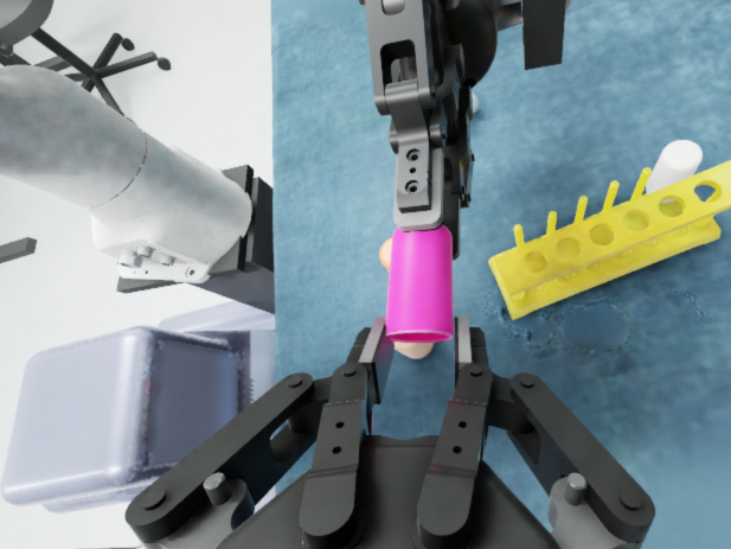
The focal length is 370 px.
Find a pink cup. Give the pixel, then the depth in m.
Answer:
[415,250], 0.166 m

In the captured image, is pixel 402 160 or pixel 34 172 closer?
pixel 402 160

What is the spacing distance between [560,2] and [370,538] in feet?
0.901

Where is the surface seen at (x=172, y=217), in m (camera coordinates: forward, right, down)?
(0.526, -0.215, -0.065)

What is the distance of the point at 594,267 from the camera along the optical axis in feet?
1.144

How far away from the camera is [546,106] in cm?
45.2

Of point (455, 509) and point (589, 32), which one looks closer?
point (455, 509)

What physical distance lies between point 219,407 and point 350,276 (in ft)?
1.067

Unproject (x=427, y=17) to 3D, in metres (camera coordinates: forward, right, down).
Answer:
(0.159, 0.029, -0.107)

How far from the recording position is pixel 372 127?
56.7 centimetres

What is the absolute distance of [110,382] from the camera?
562 mm

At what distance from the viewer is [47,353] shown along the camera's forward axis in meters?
0.634

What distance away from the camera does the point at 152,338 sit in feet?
1.928

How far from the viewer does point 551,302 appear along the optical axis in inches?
14.31

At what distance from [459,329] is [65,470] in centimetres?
58.7

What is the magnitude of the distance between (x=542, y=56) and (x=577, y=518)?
0.268 meters

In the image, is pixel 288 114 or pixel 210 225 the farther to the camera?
pixel 288 114

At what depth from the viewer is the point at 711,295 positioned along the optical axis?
0.295 m

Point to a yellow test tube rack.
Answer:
(648,232)
